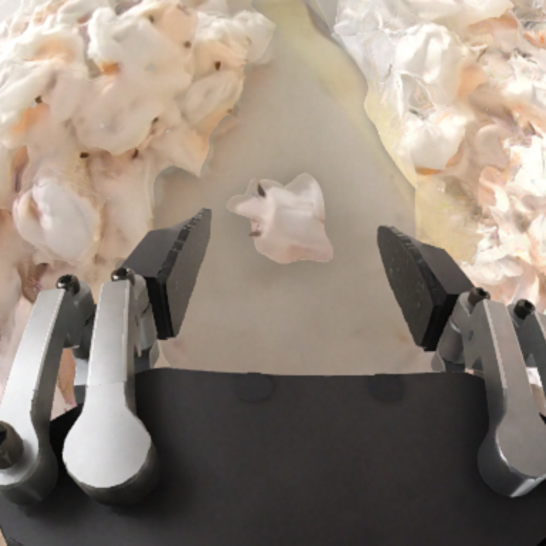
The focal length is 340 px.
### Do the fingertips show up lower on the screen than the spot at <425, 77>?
Yes.

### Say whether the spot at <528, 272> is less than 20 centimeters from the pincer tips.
yes

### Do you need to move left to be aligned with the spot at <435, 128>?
no

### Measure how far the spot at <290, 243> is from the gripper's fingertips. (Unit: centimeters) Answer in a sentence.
From the end effector fingertips to the spot at <290, 243> it is 4.7 centimeters.

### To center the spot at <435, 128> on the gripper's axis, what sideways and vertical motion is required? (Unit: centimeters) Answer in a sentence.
The in-plane displacement from the gripper axis to the spot at <435, 128> amounts to 9.4 centimeters right and 3.5 centimeters up.

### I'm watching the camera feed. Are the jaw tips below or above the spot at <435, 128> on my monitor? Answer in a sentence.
The jaw tips appear below the spot at <435, 128> in the image.

